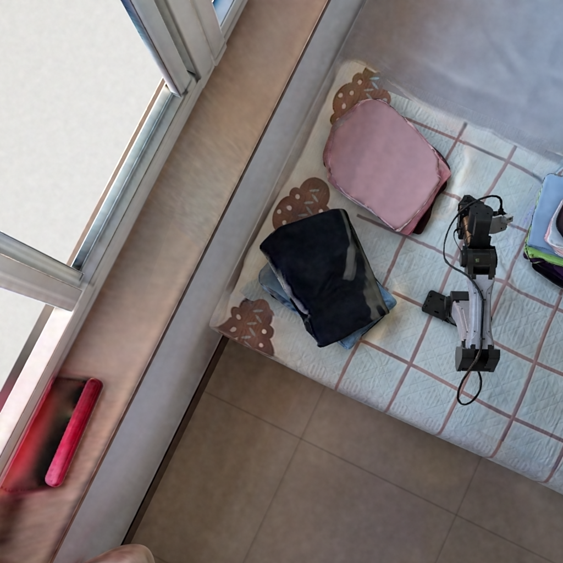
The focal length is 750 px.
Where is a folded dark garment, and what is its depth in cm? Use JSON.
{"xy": [336, 289], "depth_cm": 212.7}
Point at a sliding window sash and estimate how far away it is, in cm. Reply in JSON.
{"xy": [149, 16], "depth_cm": 148.7}
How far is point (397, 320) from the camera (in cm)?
223.6
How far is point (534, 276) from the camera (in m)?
2.233
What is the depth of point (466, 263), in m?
1.832
